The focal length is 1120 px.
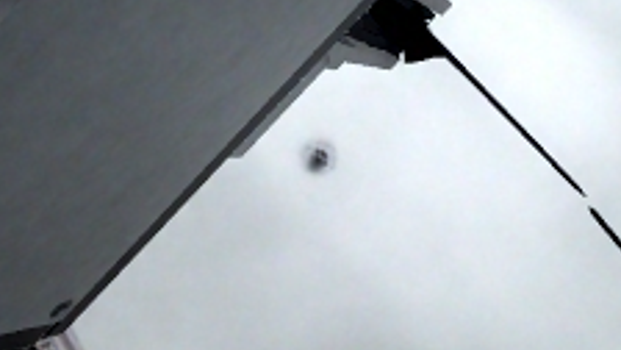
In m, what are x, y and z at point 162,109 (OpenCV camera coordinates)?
(-0.021, -0.009, 0.163)

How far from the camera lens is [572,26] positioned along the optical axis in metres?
0.375

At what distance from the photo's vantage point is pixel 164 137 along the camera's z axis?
0.562 feet

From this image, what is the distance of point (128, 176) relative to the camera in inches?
6.82

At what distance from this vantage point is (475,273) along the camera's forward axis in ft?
1.168

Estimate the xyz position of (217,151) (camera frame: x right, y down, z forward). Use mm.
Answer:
(-15, -4, 192)

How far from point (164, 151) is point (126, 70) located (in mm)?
32

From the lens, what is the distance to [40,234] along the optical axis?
167 millimetres

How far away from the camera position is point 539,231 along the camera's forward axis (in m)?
0.358

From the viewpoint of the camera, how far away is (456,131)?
0.369 metres

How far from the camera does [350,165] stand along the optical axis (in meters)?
0.369

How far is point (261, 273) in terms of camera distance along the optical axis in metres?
0.362

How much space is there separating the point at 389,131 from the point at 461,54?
0.037 meters

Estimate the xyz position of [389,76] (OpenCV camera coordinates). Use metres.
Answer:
(0.026, -0.033, 0.376)

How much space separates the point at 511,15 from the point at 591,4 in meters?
0.028
